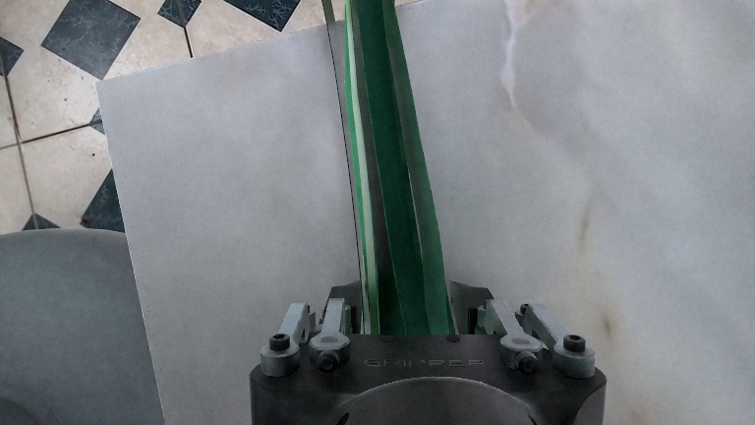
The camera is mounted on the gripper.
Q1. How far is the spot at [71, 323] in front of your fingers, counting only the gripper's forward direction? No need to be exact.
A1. Approx. 0.18 meters.

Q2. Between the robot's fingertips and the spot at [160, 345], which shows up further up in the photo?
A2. The robot's fingertips.

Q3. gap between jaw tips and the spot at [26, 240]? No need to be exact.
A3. Approx. 0.44 meters.

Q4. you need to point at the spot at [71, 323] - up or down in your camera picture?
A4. Down.

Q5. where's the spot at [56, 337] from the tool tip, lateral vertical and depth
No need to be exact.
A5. Left 0.32 meters; down 0.11 meters; forward 0.18 meters.

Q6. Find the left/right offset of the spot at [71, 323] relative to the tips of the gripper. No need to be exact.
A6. Left 0.31 meters.

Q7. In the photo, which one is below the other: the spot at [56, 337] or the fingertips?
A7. The spot at [56, 337].

